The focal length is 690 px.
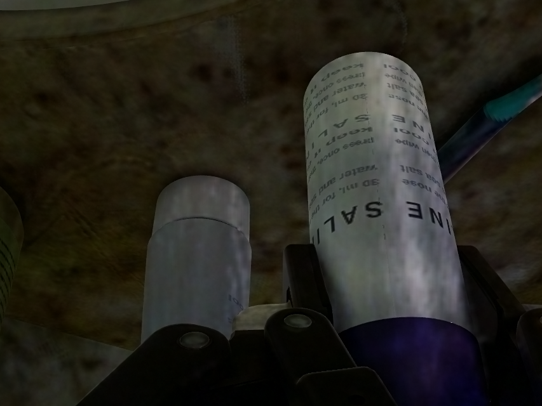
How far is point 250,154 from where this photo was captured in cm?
23.8

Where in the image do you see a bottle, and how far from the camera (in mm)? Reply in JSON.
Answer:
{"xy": [372, 139], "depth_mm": 167}

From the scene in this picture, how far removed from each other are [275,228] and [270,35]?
90mm

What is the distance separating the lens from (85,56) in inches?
8.08

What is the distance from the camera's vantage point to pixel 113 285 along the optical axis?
0.972 feet

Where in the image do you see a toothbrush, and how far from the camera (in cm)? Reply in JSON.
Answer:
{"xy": [514, 101], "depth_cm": 21.2}

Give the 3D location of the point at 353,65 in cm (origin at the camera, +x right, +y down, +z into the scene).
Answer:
(2.2, -3.7, 18.5)

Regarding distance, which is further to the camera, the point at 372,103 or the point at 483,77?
the point at 483,77

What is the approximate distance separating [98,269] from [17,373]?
0.061m

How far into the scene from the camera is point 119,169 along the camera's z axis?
0.242 m

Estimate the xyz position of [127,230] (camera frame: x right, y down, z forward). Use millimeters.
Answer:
(-55, 11, 268)

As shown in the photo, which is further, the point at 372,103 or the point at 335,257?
the point at 372,103

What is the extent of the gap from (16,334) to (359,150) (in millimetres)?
210

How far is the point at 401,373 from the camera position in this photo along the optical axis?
12.9 cm

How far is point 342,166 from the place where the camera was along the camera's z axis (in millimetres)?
165

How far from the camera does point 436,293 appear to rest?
0.141 m

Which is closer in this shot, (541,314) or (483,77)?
(541,314)

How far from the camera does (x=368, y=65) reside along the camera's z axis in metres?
0.184
